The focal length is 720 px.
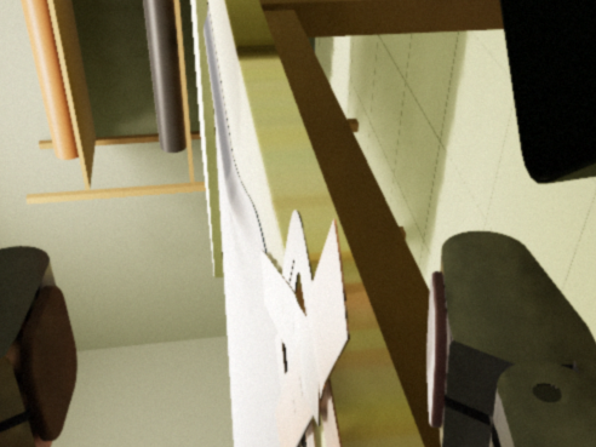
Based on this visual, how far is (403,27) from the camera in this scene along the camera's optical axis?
3.266 ft

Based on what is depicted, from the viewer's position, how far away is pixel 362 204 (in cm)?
56.2

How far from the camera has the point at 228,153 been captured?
725 millimetres

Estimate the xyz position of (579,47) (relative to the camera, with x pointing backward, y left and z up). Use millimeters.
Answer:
(-720, -284, 177)

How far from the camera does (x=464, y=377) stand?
0.478 ft

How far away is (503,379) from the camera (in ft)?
0.429

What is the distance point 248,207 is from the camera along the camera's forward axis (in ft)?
1.717

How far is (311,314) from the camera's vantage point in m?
0.230

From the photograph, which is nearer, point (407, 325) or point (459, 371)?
point (459, 371)

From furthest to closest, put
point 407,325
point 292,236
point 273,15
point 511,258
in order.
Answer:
point 273,15
point 407,325
point 292,236
point 511,258

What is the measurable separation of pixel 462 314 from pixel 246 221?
40.0 cm

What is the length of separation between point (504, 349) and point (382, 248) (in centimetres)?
37.3

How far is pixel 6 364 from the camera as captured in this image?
14.6cm

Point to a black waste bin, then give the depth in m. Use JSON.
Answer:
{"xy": [561, 49], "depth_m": 0.719}

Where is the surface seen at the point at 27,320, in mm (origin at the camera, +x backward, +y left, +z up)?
(-158, 59, -21)

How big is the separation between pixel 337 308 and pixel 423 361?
245 mm

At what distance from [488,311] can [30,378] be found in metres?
0.097
